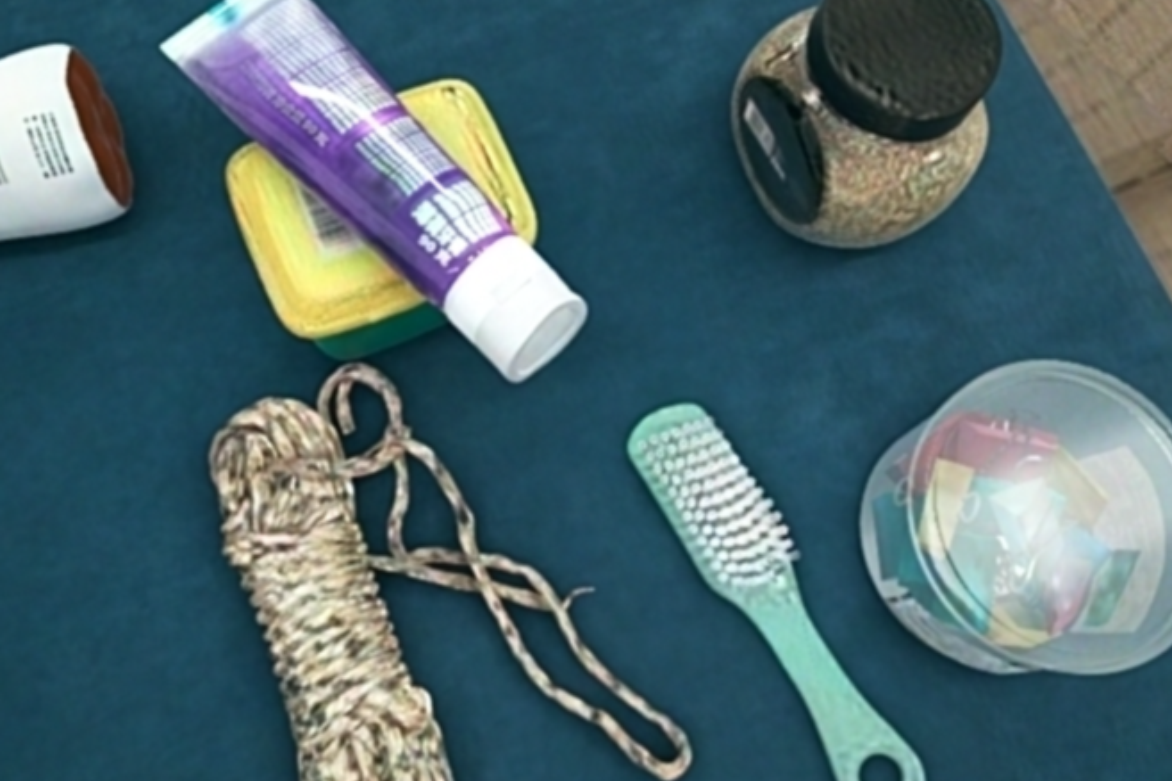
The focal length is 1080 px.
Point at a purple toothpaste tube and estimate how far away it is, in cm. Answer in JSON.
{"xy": [404, 168], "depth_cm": 32.8}
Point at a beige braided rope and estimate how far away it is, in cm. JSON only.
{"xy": [300, 493], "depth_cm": 36.1}
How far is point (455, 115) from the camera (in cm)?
36.4
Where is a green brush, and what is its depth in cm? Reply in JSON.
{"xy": [709, 484], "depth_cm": 40.0}
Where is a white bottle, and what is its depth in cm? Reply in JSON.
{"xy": [4, 139], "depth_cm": 36.3}
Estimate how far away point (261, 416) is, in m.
0.37
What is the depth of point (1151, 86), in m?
1.29
